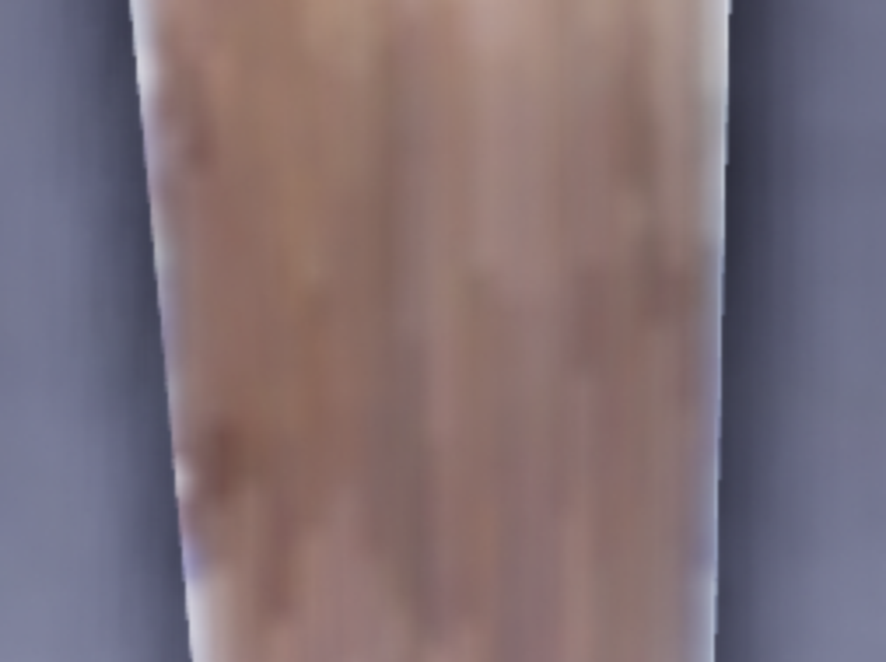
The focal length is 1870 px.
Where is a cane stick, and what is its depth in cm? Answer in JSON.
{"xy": [418, 348], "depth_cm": 5.7}
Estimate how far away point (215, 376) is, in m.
0.06
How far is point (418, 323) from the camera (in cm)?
5.7
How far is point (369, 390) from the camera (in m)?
0.06
